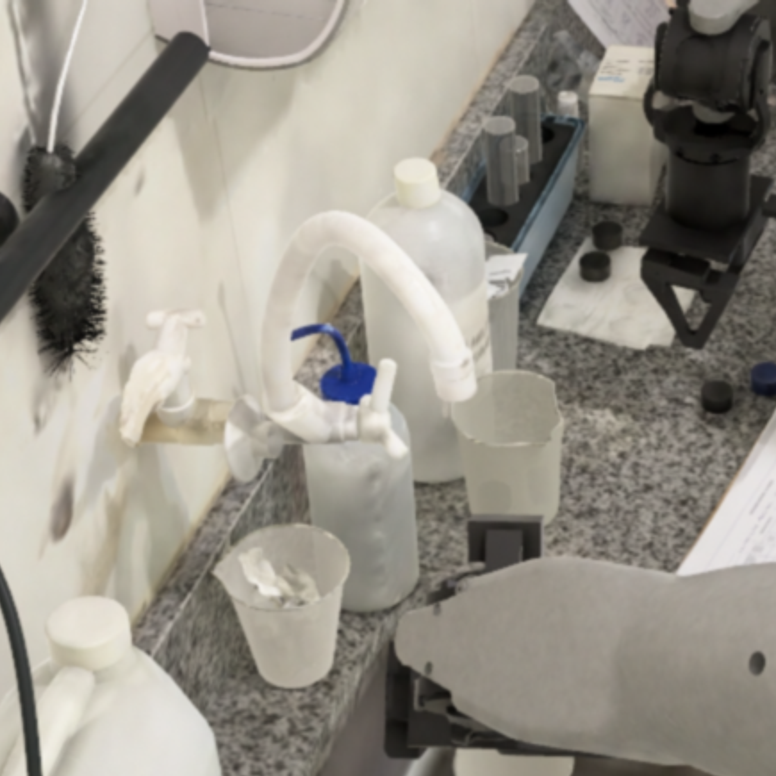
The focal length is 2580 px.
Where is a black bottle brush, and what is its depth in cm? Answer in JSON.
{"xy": [63, 277], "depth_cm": 139.9}
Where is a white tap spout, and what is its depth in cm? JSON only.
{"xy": [448, 345], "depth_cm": 131.5}
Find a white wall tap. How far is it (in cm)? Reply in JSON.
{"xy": [148, 393], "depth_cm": 148.3}
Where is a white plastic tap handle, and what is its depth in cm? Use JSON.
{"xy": [377, 420], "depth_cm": 154.3}
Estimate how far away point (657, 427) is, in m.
1.89
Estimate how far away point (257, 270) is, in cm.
171.1
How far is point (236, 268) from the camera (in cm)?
167.8
